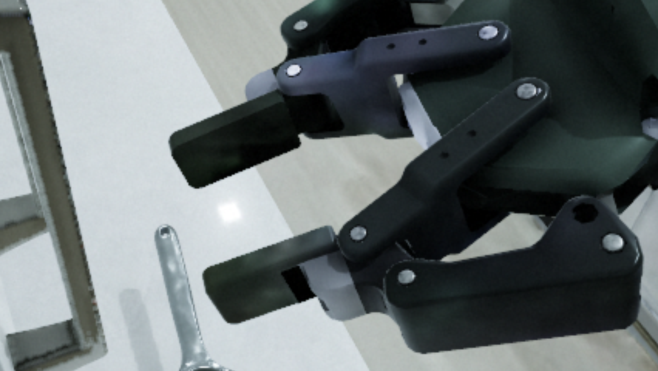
between point (84,214) and point (604,246) which is further from camera -> point (84,214)
how far away is point (121,269) from the camera in this shot
Measure in metres. Leave out the unit. -> 1.012
how much behind point (27,231) is point (90,36)
Measure in metres. Leave out the unit. -> 1.010
Camera distance of point (601,118) (metres)? Leave out the unit. -> 0.221
I'd like the distance from the camera to point (434,127). Measure in metres. Leave out the unit. -> 0.235
Estimate, in the real 3D scene, the distance from point (121,269) to point (604,246). Measure in metres. Leave out the unit. -> 0.880
